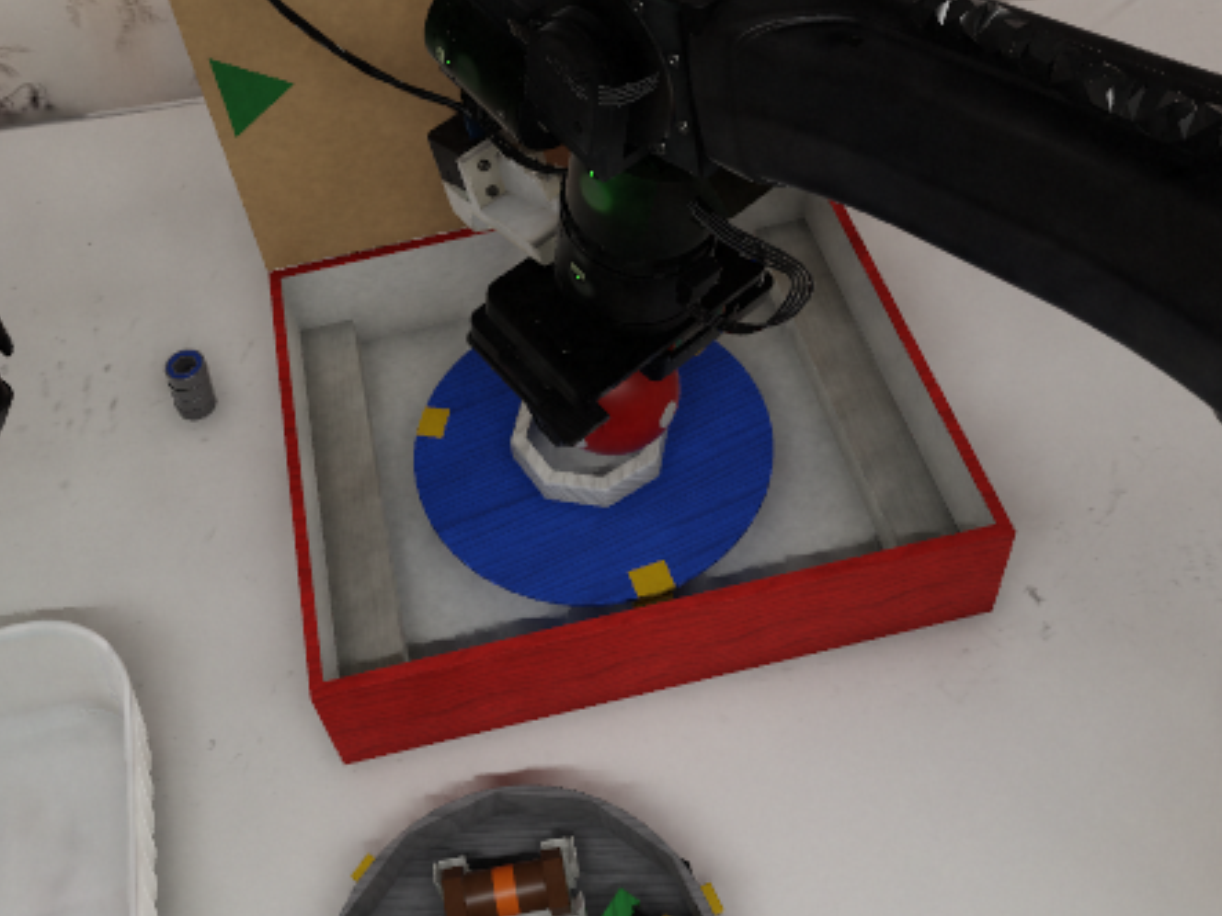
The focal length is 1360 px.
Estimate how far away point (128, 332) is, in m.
0.79
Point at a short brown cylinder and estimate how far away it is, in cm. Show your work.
Pixel: (475, 892)
Edges: (444, 903), (565, 880)
Apparent size = sqrt((565 - 444)^2 + (903 - 880)^2) = 123 px
Physical size ≈ 4.7 cm
Distance = focal length * physical size / apparent size = 1360 * 4.7 / 123 = 52.0 cm
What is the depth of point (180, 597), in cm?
66.9
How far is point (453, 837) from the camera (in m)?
0.56
